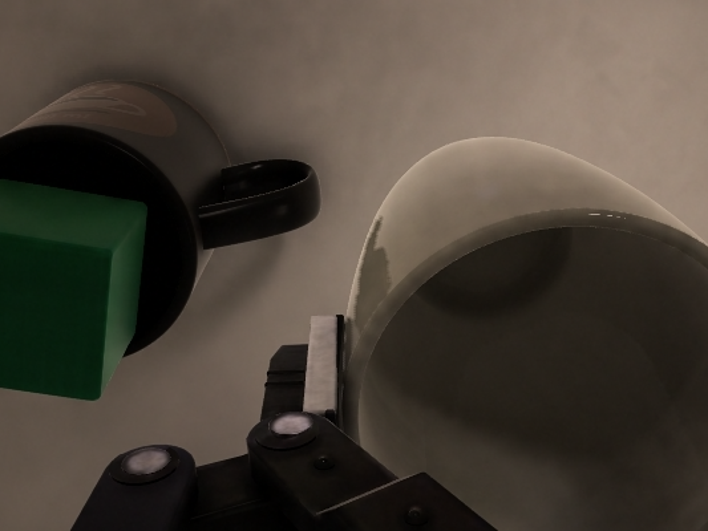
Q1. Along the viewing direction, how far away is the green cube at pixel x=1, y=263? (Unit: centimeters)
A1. 24.6 cm

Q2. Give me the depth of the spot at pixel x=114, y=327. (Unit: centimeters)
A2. 26.8 cm

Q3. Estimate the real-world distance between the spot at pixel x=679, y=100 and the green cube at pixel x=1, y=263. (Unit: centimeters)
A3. 27.8 cm

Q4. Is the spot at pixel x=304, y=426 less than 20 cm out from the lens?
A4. yep

